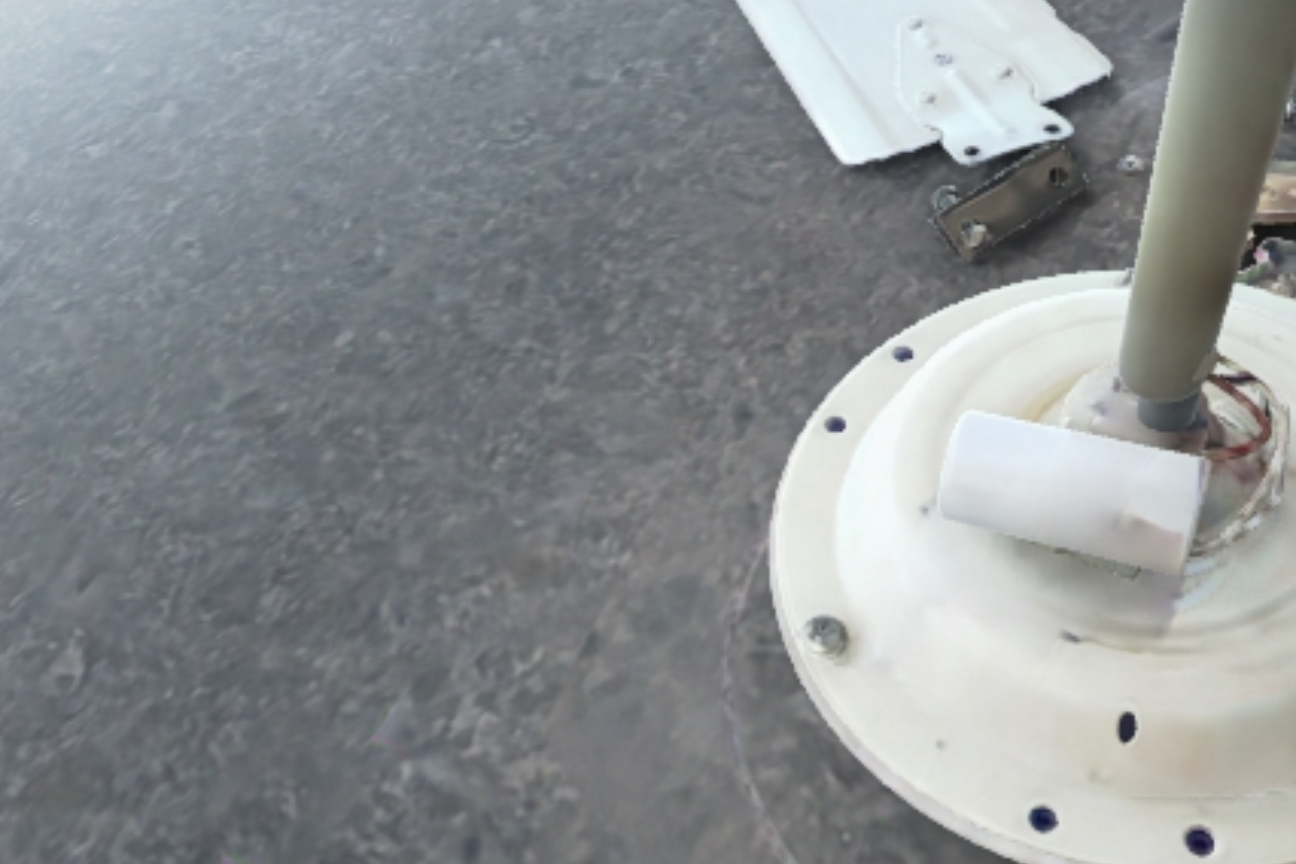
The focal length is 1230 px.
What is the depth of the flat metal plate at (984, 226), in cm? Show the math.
Real span ≈ 6.1 cm
Opposite edges: (937, 233), (1068, 155)
Span in pixels = √((1068 - 937)² + (233 - 155)²) = 152 px
Depth = focal length · real span / span in pixels = 1230 · 6.1 / 152 = 49.4 cm
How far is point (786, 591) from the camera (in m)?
0.336
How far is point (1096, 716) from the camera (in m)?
0.278
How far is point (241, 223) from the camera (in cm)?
57.8
